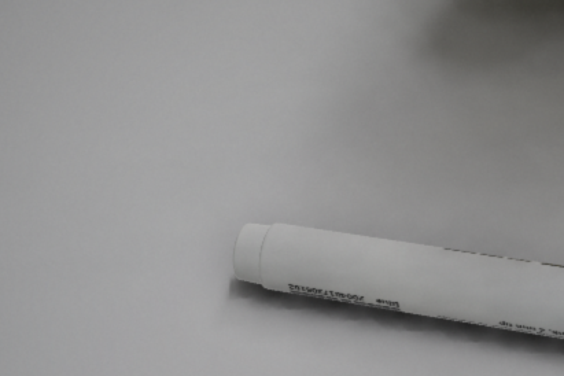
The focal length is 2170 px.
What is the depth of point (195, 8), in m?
0.575
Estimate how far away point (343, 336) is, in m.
0.466
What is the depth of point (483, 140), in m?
0.520
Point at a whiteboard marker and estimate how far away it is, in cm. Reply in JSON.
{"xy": [321, 261], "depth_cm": 46.5}
